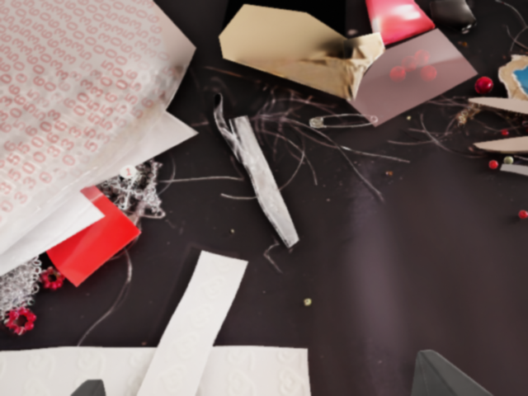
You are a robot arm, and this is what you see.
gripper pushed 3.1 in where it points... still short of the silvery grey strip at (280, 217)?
yes
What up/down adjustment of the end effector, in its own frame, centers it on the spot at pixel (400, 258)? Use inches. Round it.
down 3 in
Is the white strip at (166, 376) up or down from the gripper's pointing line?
down
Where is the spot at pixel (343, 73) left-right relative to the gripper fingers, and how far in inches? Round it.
right 2 in
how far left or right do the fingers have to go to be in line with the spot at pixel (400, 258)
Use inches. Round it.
right 3 in
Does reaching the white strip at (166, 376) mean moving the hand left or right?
left
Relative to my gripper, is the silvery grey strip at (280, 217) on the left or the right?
right
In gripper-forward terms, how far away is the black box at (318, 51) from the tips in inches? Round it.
9 in
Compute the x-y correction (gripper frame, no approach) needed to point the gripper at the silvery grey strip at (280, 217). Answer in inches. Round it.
right 1 in; down 2 in
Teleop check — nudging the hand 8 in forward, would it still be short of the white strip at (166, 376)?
no
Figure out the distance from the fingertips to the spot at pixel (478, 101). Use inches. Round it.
10 in
